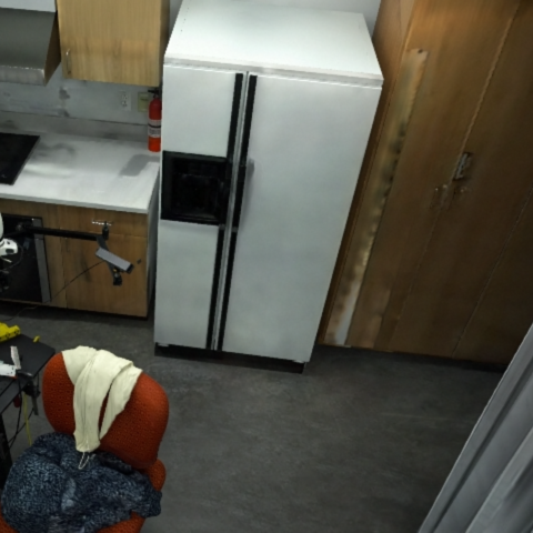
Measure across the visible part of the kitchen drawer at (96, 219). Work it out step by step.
True size ≈ 45.4 cm
Edge pixels: (58, 216), (148, 225)
Size in the image = √((148 − 58)² + (225 − 216)²) = 90 px
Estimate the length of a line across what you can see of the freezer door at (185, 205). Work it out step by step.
True size ≈ 32.3 cm
Edge pixels: (158, 202), (230, 210)
Size in the image = √((230 − 158)² + (210 − 202)²) = 72 px
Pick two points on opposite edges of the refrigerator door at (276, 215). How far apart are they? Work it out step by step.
True size ≈ 50.9 cm
Edge pixels: (232, 210), (345, 224)
Size in the image = √((345 − 232)² + (224 − 210)²) = 114 px
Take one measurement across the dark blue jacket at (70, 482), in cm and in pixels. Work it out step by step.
True size ≈ 51.9 cm
Edge pixels: (5, 482), (150, 482)
Size in the image = 150 − 5 = 145 px
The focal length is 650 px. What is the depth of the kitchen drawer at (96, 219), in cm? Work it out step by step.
Depth = focal length × true size ÷ size in the image = 650 × 45.4 ÷ 90 = 327.9 cm
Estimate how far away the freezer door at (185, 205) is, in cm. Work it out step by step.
Depth = focal length × true size ÷ size in the image = 650 × 32.3 ÷ 72 = 291.6 cm
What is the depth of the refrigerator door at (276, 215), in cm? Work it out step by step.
Depth = focal length × true size ÷ size in the image = 650 × 50.9 ÷ 114 = 290.2 cm
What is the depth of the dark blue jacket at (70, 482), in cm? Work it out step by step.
Depth = focal length × true size ÷ size in the image = 650 × 51.9 ÷ 145 = 232.7 cm
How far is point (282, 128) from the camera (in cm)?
259.8
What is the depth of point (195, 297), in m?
3.241
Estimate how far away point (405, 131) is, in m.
2.724
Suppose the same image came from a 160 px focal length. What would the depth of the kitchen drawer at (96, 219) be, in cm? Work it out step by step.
Depth = focal length × true size ÷ size in the image = 160 × 45.4 ÷ 90 = 80.7 cm
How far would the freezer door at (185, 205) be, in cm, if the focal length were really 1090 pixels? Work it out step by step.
Depth = focal length × true size ÷ size in the image = 1090 × 32.3 ÷ 72 = 489.0 cm
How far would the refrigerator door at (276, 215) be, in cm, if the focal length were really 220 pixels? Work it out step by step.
Depth = focal length × true size ÷ size in the image = 220 × 50.9 ÷ 114 = 98.2 cm
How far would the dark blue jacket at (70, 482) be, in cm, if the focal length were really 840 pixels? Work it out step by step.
Depth = focal length × true size ÷ size in the image = 840 × 51.9 ÷ 145 = 300.7 cm
